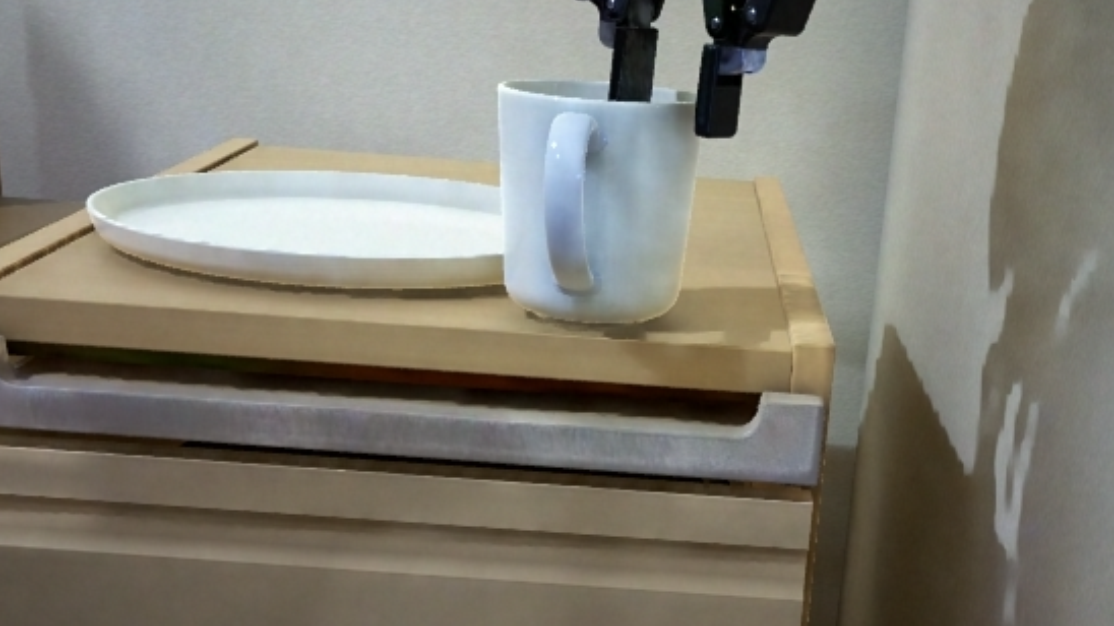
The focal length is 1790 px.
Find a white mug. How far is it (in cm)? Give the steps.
Position in the image: (560, 212)
Edge pixels: (502, 203), (692, 203)
Size in the image = 692 − 502 = 190 px
True size ≈ 8.4 cm
Distance = focal length × true size ÷ size in the image = 1790 × 8.4 ÷ 190 = 79.1 cm
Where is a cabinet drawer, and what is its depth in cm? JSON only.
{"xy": [370, 624], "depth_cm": 80.5}
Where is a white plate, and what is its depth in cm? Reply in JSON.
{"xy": [322, 244], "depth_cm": 90.2}
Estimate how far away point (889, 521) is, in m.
1.31
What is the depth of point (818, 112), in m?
1.46
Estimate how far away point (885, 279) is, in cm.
144.1
